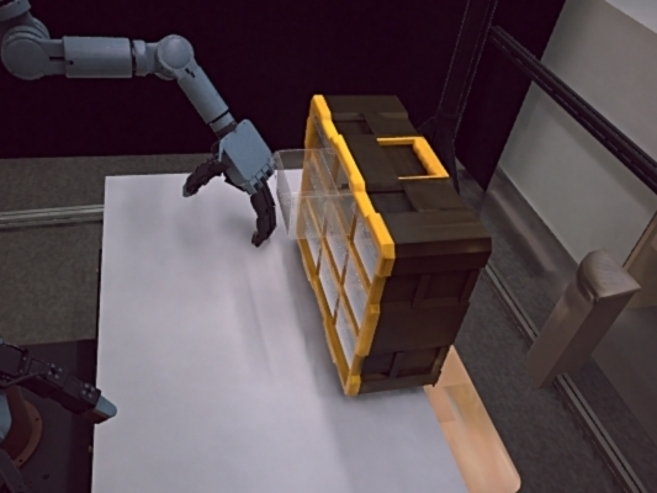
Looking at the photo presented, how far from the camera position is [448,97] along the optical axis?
212.6 cm

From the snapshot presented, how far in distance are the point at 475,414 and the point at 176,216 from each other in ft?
2.236

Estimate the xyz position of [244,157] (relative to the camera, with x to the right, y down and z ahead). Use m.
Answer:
(-0.153, -0.163, 1.072)

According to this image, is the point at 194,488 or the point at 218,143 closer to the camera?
the point at 194,488

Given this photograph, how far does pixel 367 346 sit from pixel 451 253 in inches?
7.33

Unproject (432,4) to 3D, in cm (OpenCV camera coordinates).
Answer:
(40.8, -95.4, 232.8)

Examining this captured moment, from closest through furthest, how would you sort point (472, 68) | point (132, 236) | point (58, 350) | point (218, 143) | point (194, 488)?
point (194, 488) → point (218, 143) → point (132, 236) → point (58, 350) → point (472, 68)

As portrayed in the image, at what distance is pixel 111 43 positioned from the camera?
996mm

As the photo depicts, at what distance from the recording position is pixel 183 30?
2.100m

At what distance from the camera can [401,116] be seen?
97.1 centimetres

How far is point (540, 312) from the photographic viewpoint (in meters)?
2.013

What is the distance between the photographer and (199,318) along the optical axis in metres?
0.999

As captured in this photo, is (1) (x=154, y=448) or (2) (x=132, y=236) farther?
(2) (x=132, y=236)

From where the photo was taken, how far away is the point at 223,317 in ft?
3.308

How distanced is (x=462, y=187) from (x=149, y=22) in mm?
1396

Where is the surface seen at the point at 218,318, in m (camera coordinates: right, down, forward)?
(-0.188, 0.123, 1.005)

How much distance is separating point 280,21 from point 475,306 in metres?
1.242

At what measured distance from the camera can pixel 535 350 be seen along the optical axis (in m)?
1.783

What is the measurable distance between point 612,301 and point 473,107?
3.993ft

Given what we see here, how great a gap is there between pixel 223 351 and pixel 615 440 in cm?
126.1

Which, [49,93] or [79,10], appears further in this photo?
[49,93]

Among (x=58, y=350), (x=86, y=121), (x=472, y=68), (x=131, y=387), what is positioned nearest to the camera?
(x=131, y=387)

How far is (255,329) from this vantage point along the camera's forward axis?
0.997 metres
